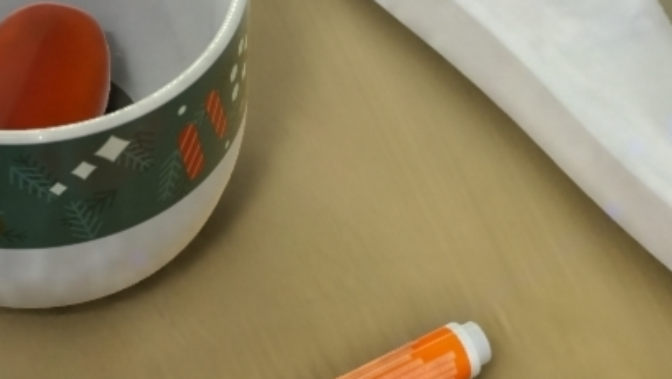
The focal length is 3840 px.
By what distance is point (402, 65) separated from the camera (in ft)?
3.653

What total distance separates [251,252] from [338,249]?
2.4 cm

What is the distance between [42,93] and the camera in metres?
1.038

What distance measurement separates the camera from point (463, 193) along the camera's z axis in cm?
108.1

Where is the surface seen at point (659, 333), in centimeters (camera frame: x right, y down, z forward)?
(8.8, 3.9, 104.7)

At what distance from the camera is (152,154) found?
0.994 meters

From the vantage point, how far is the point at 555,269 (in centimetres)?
106.2

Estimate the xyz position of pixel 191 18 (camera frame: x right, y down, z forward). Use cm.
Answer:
(-4.0, -4.8, 107.2)

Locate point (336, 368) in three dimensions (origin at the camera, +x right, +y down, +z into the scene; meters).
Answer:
(0.000, 0.048, 1.039)

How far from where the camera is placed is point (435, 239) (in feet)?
3.508

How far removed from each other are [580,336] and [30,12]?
0.577ft

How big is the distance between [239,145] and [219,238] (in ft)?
0.120

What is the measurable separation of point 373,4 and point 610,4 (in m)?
0.085

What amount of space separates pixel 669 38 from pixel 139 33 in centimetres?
15.0

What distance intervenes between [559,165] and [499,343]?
0.060 meters

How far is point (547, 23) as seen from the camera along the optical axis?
1.072 metres

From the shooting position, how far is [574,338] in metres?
1.046

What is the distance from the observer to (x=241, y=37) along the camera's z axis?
1.009 m
